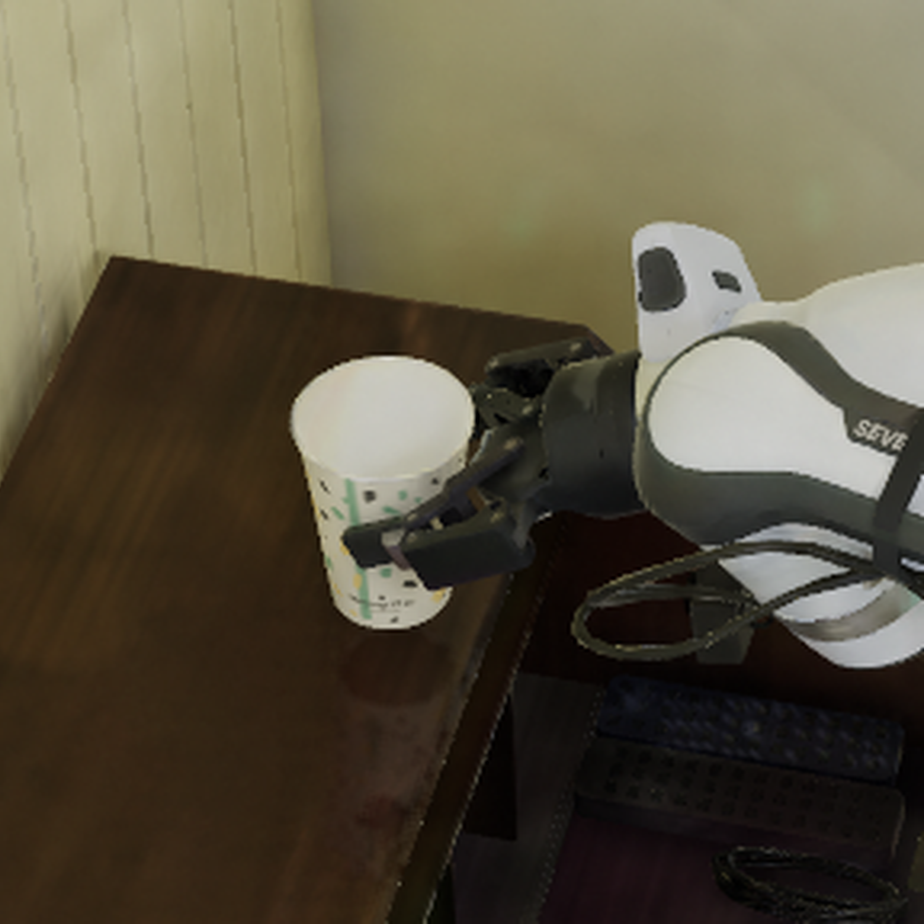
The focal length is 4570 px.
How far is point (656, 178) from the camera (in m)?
2.904
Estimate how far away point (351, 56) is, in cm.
291.3
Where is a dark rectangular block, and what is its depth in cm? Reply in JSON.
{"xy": [717, 787], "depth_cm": 248.0}
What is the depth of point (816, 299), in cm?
202.8
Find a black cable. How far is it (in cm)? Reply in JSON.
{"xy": [806, 903], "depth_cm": 242.1}
